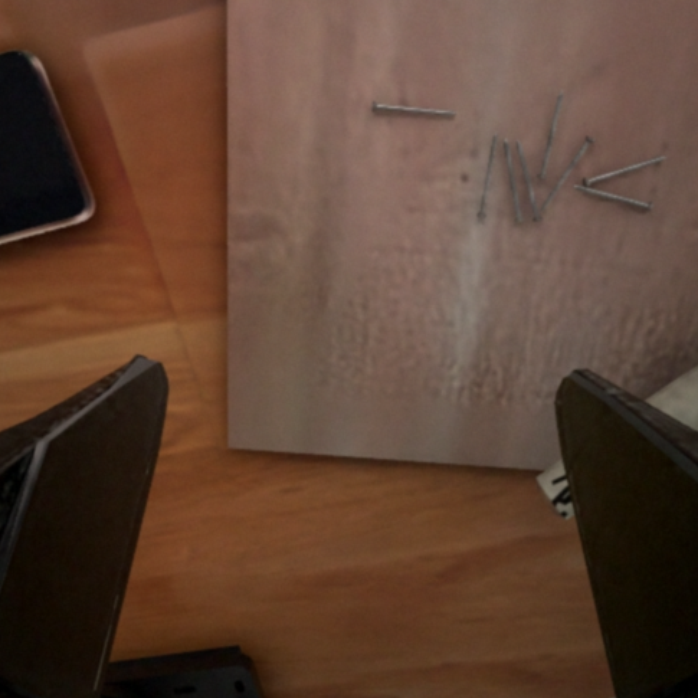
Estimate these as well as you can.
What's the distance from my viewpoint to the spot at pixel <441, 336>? 14 inches
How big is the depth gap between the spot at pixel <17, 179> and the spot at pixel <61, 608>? 9 inches
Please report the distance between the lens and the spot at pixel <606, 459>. 5 inches
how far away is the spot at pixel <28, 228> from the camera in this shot 13 inches
